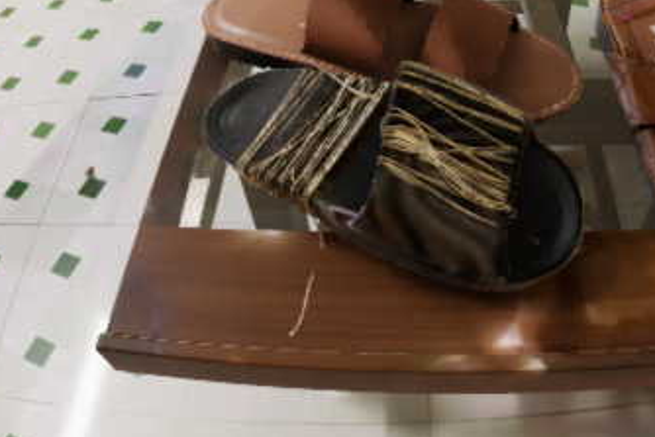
1. How much is the width of the black slide sandal @ (422, 206)?
Looks like 99 millimeters.
2. How far away does the black slide sandal @ (422, 206) sit from the point where this was shot?
Around 277 millimeters.
